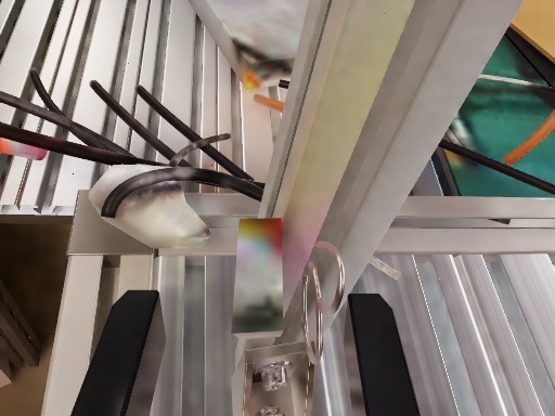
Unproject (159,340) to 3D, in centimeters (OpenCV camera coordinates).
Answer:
(-2.6, 3.0, 11.1)

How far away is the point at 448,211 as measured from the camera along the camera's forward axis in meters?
0.287

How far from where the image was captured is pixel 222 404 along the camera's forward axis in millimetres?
206

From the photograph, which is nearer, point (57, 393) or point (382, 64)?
point (382, 64)

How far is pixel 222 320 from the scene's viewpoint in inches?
8.98

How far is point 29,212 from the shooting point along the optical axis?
0.308 meters

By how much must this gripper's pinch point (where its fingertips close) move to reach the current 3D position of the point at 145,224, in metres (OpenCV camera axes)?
(-0.055, -0.018, 0.113)

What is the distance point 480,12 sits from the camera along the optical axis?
0.274 ft

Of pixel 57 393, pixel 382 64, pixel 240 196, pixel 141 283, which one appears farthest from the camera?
pixel 240 196

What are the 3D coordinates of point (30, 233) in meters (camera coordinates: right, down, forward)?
(-0.531, 0.055, 1.068)

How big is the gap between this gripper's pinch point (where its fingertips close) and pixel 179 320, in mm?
119

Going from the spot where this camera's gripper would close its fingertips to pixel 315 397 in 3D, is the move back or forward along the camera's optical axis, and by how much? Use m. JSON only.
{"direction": "forward", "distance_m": 0.098}

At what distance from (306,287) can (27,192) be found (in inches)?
9.36

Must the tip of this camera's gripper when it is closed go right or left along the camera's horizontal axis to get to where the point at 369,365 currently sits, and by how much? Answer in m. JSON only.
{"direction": "right", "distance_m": 0.023}

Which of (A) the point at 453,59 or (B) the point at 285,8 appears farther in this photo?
(B) the point at 285,8

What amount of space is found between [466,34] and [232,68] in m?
0.333

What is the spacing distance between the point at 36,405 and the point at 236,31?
786 millimetres

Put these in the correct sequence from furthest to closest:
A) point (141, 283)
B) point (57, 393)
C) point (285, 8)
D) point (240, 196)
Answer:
point (285, 8)
point (240, 196)
point (141, 283)
point (57, 393)

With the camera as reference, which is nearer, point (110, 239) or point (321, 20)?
point (321, 20)

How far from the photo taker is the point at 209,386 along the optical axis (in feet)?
0.688

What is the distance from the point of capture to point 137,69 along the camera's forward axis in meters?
0.386

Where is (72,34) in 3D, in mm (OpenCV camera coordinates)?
(-166, -140, 401)

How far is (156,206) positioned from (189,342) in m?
0.065

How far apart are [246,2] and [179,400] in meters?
0.330

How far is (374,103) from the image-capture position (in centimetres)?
11.0

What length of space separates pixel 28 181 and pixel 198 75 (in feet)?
0.532

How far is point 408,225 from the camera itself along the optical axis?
0.291 meters
